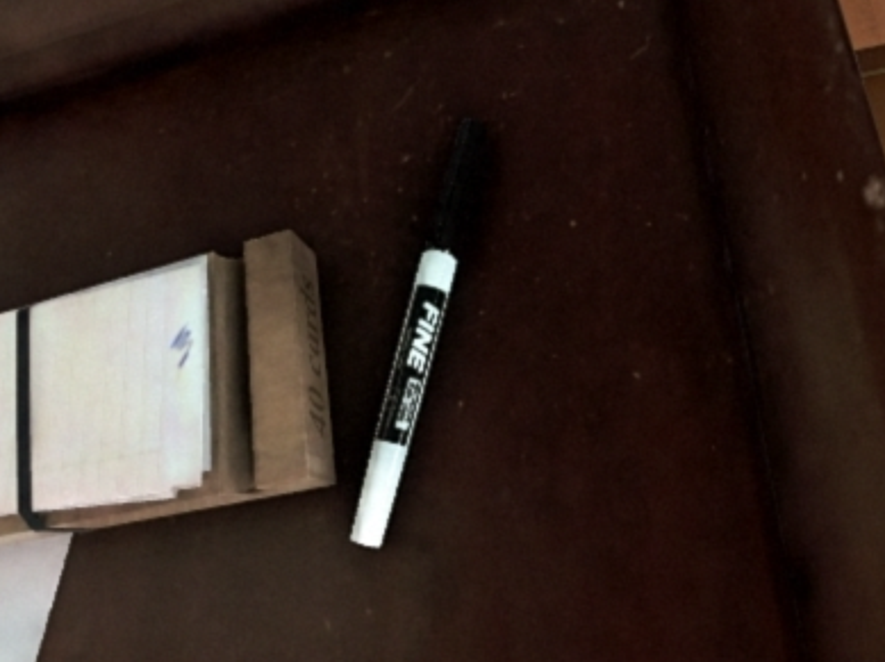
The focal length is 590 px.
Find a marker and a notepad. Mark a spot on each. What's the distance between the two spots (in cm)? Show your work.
Marker: at (374, 481), depth ≈ 16.9 cm
Notepad: at (144, 385), depth ≈ 18.3 cm
Difference across the image ≈ 7.7 cm
Depth difference = 18.3 - 16.9 = 1.4 cm
Total distance = √(difference across the image² + depth difference²) = √(7.7² + 1.4²) = 7.8 cm
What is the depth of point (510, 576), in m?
0.16
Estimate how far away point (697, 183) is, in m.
0.17
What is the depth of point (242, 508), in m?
0.19
